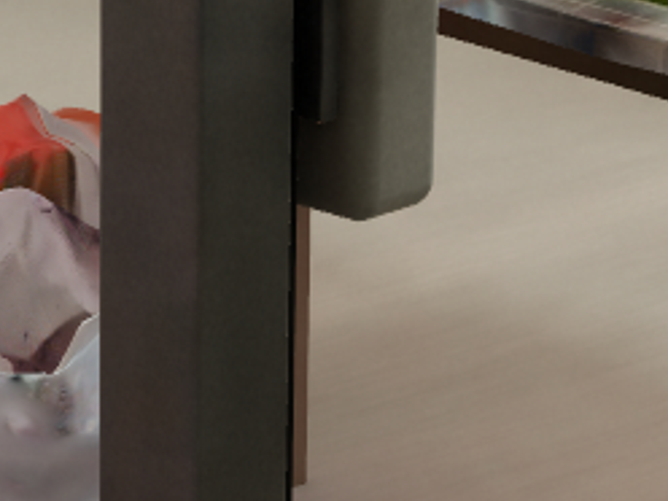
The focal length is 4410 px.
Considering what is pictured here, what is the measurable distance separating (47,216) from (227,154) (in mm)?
921

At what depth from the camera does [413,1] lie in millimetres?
3189

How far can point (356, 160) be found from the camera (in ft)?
10.48

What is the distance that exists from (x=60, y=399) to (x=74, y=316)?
0.32 m

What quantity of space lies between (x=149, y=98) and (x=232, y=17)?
86 millimetres

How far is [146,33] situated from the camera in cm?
311.2

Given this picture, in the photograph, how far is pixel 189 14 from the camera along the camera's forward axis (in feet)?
10.10

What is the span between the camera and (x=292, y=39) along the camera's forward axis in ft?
10.34

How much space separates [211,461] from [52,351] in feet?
2.85

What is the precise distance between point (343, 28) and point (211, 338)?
24.2 centimetres

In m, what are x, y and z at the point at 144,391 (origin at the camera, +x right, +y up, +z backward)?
(-0.137, -0.102, -3.196)

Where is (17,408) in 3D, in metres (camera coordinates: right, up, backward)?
(-0.268, -0.133, -3.744)

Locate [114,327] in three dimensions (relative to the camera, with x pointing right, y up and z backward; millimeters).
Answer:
(-159, -56, -3203)

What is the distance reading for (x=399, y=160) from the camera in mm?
3218

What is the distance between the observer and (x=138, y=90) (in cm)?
313.1

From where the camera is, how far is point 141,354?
3.19 m

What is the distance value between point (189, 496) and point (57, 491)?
22.81 inches

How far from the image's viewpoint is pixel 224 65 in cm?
310.3
